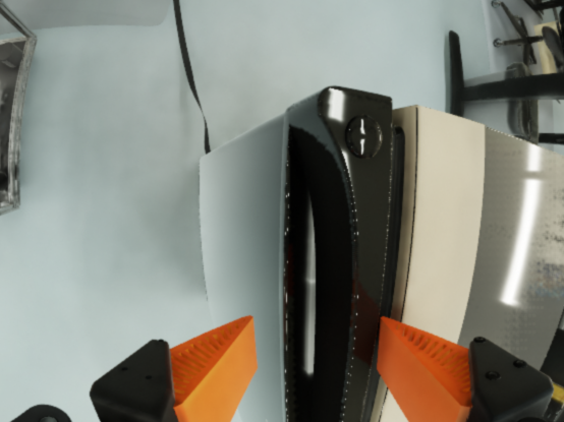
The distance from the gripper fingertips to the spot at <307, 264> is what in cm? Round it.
3 cm

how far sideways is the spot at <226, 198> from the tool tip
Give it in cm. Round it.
left by 8 cm

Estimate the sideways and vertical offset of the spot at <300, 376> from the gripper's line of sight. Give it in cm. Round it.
left by 1 cm and down by 3 cm

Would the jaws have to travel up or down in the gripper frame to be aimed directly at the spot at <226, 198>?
up

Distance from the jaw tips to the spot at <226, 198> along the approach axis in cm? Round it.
14 cm

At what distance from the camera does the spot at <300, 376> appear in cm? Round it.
12 cm

